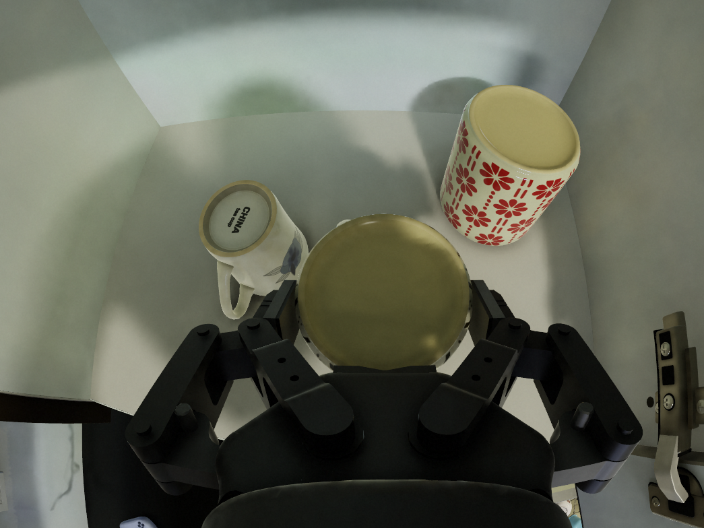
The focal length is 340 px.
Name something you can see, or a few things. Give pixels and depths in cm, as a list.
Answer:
- white floral cup [272,238]: 19.3 cm
- red floral mug [526,157]: 16.5 cm

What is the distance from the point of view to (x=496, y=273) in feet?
0.780

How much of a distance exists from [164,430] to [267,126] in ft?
0.968

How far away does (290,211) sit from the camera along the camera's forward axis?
27.0 cm

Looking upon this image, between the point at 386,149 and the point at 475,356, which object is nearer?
the point at 475,356

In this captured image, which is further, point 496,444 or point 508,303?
point 508,303

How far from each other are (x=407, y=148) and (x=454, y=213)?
8.3cm

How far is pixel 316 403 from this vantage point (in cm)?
7.4

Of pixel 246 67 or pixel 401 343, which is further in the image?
pixel 246 67

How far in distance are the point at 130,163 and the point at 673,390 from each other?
46.0 cm

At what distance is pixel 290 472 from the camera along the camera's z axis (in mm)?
65

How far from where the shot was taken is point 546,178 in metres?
0.160

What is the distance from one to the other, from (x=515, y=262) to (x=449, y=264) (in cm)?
12.6

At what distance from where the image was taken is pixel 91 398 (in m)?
0.229

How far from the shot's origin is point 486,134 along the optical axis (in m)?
0.172

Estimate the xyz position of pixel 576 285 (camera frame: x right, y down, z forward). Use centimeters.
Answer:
(17.7, 1.9, 22.8)

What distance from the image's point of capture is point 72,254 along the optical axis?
0.221 meters

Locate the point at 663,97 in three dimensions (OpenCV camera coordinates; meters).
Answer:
(0.180, -0.097, 0.120)
